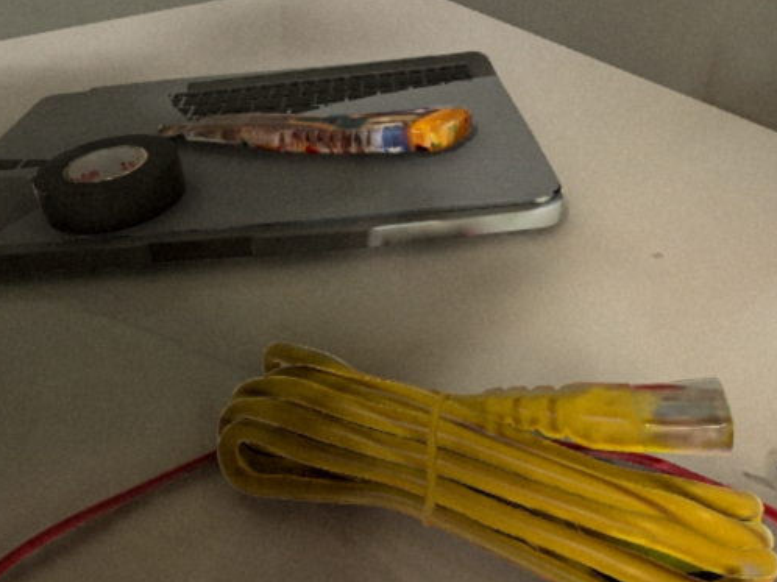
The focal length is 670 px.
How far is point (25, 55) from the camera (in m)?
0.63
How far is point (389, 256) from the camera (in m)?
0.28
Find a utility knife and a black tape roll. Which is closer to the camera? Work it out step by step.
Utility knife: pixel (378, 134), depth ~ 31.4 cm
Black tape roll: pixel (91, 194), depth ~ 28.5 cm
Compare the depths: 28.5 < 31.4
Answer: black tape roll
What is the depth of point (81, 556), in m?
0.18
